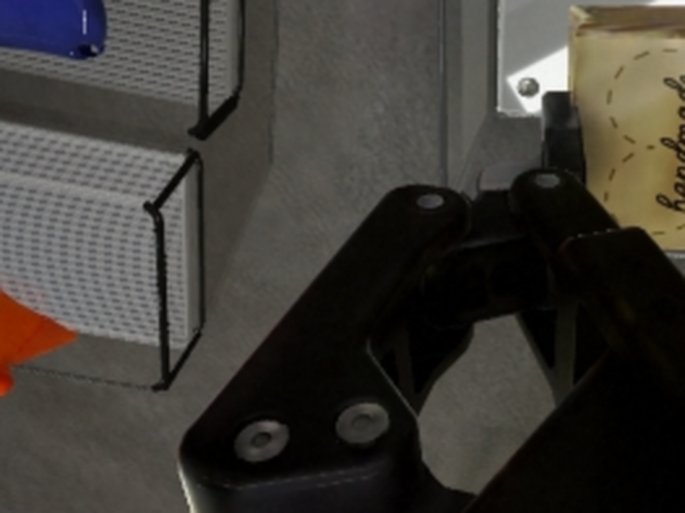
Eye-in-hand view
Give me the depth of the spot at pixel (618, 92).
1) 63 cm
2) 134 cm
3) 30 cm
4) 14 cm
4) 14 cm
Depth-wise, which is further back, the spot at pixel (446, 201) or the spot at pixel (136, 509)?
1) the spot at pixel (136, 509)
2) the spot at pixel (446, 201)
1) the spot at pixel (136, 509)
depth of the spot at pixel (345, 285)
1) 10 cm
2) 2 cm
3) 6 cm
4) 4 cm
1) 10 cm
nearer the camera? the spot at pixel (37, 459) or the spot at pixel (566, 204)
1) the spot at pixel (37, 459)
2) the spot at pixel (566, 204)
2) the spot at pixel (566, 204)
What's the depth of the spot at pixel (363, 3) in this frame?
1) 28 cm
2) 42 cm
1) 28 cm
Any idea how far the spot at pixel (345, 285) is from the spot at pixel (446, 201)?
1) 4 cm
2) 2 cm
2) 2 cm
What's the spatial distance between the spot at pixel (37, 459) and the spot at pixel (363, 3)?
1) 11 cm
2) 32 cm
3) 16 cm
4) 23 cm
2) 32 cm
